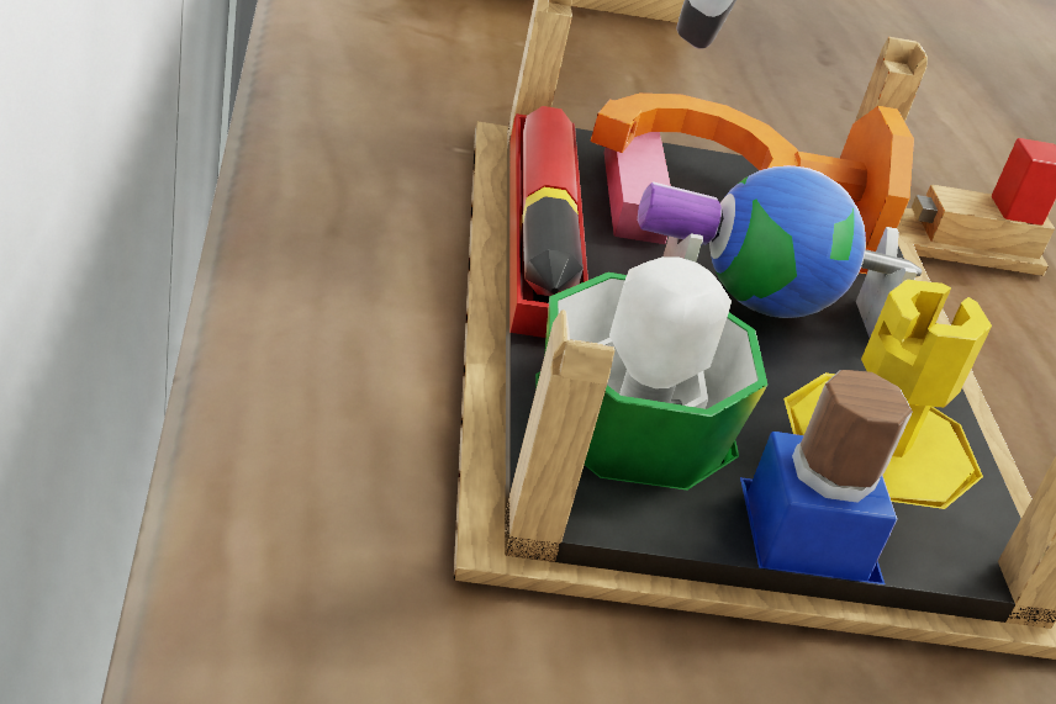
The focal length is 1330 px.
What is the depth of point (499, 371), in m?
0.391
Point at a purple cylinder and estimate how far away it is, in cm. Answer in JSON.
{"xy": [656, 200], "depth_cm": 40.4}
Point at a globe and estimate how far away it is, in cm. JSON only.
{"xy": [782, 212], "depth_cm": 39.6}
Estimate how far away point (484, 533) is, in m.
0.336
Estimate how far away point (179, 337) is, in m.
0.934
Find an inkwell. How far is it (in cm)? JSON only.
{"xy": [788, 508], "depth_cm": 32.4}
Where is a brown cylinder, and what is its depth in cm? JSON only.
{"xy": [845, 405], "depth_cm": 31.6}
